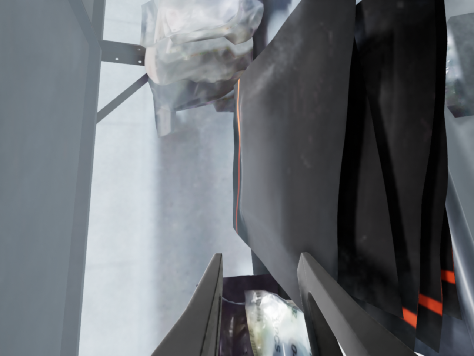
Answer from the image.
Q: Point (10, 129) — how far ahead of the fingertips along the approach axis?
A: 0.21 m
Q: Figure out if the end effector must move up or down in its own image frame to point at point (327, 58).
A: up
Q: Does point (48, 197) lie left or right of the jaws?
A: left
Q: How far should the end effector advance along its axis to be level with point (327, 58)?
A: 0.07 m
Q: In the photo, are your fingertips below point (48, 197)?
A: yes
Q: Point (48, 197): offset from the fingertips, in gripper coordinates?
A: left by 0.32 m, down by 0.13 m and forward by 0.23 m
